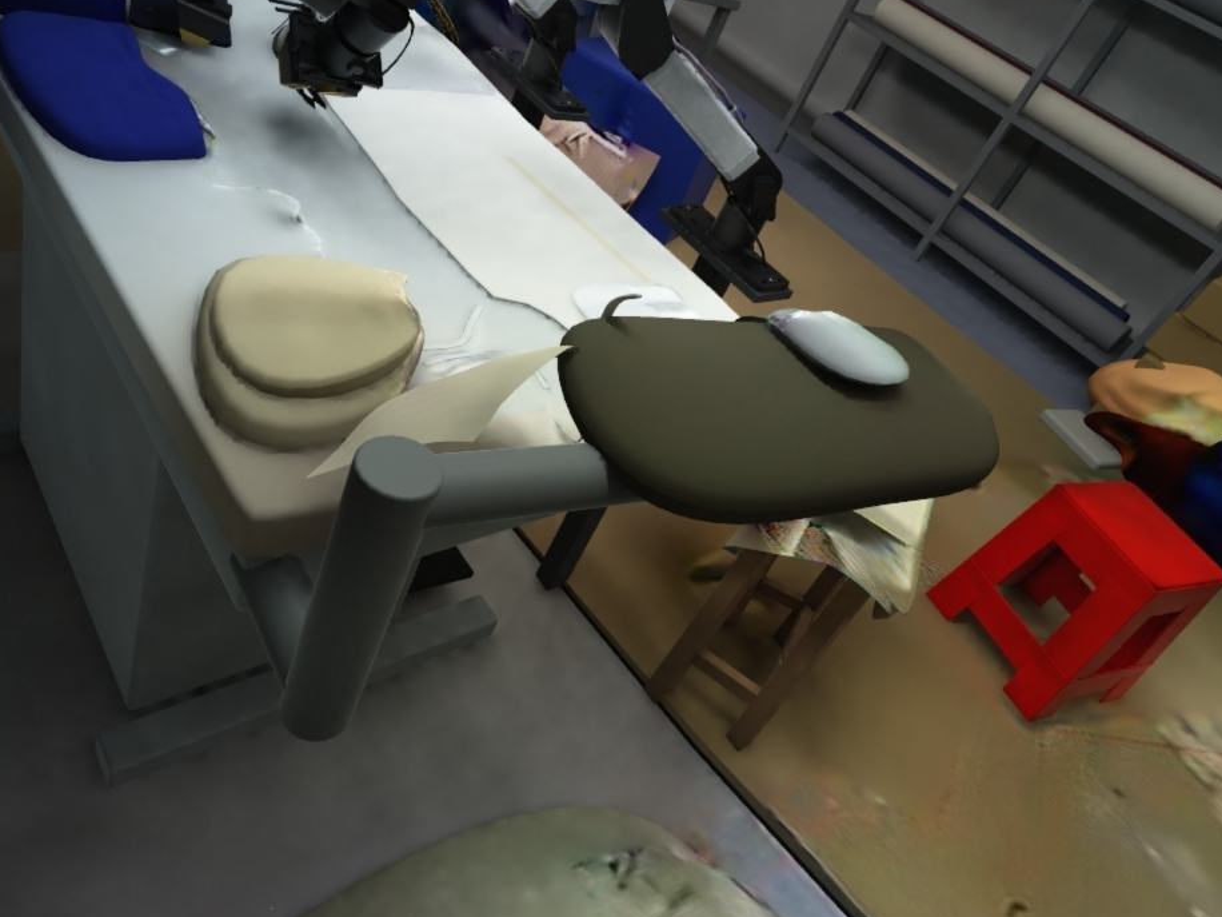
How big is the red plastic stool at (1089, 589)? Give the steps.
Actual size ≈ 43.2 cm
Endpoints: (1008, 658), (1172, 521)
Size in pixels = √((1172 - 1008)² + (658 - 521)²) = 214 px
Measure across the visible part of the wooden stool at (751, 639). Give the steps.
Actual size ≈ 18.8 cm
Endpoints: (703, 604), (804, 678)
Size in pixels = √((804 - 703)² + (678 - 604)²) = 125 px
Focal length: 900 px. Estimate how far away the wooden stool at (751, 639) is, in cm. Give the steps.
Depth = focal length · actual size / size in pixels = 900 · 18.8 / 125 = 135.4 cm
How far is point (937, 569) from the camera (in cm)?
210.9
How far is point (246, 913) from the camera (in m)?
1.079
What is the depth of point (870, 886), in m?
1.395
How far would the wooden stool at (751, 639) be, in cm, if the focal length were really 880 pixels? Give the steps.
Depth = focal length · actual size / size in pixels = 880 · 18.8 / 125 = 132.4 cm
